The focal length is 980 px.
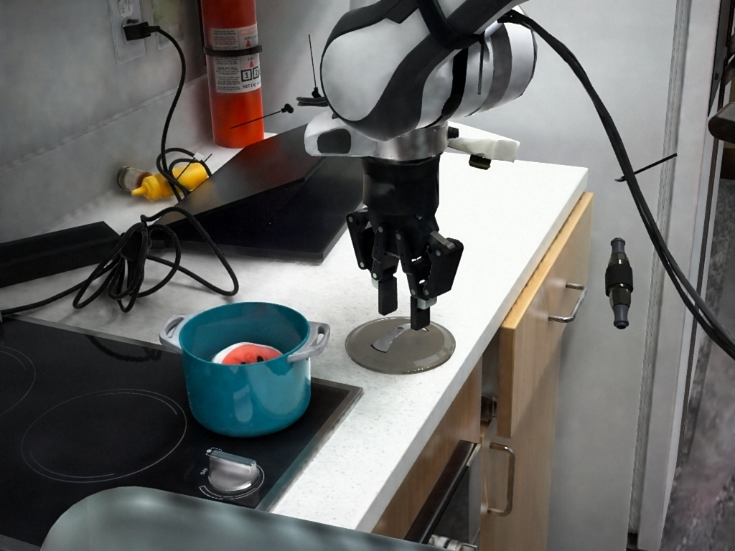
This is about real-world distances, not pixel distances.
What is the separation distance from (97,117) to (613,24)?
0.757 meters

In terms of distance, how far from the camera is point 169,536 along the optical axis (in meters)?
0.150

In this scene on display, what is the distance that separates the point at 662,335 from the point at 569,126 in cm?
38.1

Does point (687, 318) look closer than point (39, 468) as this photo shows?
No

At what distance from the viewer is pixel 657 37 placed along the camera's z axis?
142.3 cm

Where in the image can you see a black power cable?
[118,245]

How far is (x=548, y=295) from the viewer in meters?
1.259

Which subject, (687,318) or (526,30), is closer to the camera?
(526,30)

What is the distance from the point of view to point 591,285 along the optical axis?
1623 millimetres

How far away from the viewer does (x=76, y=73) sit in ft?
4.356

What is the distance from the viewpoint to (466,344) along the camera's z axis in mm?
1000

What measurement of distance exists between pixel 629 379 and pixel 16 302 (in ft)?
3.350

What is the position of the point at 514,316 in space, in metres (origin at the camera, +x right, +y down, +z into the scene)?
(0.169, 0.048, 1.131)

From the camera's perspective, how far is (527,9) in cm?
147.8

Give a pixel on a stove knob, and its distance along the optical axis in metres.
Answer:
(239, 472), 0.788 metres

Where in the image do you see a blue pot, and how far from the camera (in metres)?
(238, 402), 0.822 metres

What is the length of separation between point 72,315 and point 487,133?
494mm

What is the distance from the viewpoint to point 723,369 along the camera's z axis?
2.608 m

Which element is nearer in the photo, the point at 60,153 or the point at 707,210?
the point at 60,153

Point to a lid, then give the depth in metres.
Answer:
(386, 356), 0.962 metres

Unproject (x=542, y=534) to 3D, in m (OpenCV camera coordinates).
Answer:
(0.307, 0.454, 1.722)
